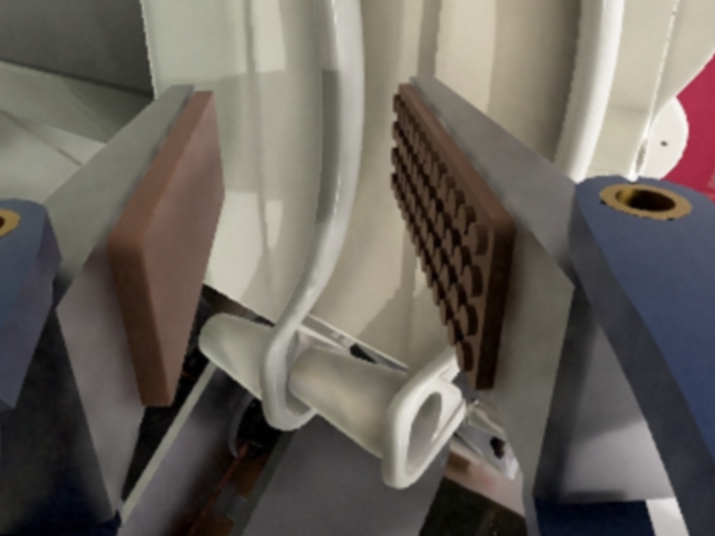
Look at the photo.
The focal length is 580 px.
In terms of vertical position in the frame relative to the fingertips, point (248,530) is further down.
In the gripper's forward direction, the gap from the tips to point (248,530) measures 181 millimeters.
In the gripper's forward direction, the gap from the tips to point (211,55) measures 83 millimeters.
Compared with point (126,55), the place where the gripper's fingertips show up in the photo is lower.
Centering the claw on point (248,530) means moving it 42 millimeters left and 364 millimeters down.
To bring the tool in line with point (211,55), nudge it left.
